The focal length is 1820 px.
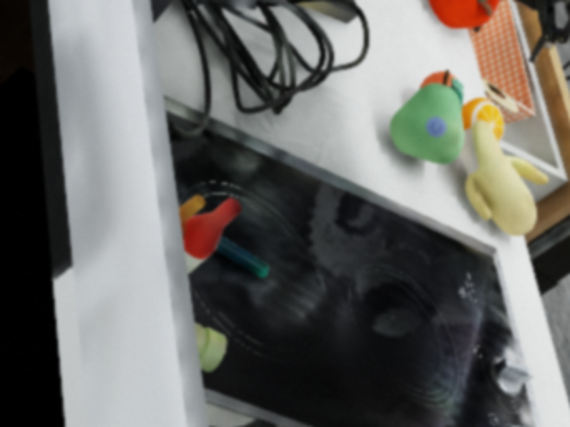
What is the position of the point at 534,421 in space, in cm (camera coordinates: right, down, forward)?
(24.2, 20.2, 176.3)

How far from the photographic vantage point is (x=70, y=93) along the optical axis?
1502 mm

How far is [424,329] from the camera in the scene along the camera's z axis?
1711mm

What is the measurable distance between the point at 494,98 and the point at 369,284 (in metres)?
0.581

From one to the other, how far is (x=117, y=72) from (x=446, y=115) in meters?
0.476

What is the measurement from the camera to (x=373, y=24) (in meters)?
1.973

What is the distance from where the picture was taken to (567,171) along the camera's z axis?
226.9 centimetres

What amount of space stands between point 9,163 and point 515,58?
86.7 centimetres

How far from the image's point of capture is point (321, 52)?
168.8 cm

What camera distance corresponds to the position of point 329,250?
167.0 centimetres

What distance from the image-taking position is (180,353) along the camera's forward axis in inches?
50.64

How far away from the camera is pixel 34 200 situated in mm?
1659

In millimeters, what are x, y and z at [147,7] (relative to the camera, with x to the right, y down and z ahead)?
(-112, -168, 1489)

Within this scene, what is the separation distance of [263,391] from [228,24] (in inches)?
15.79
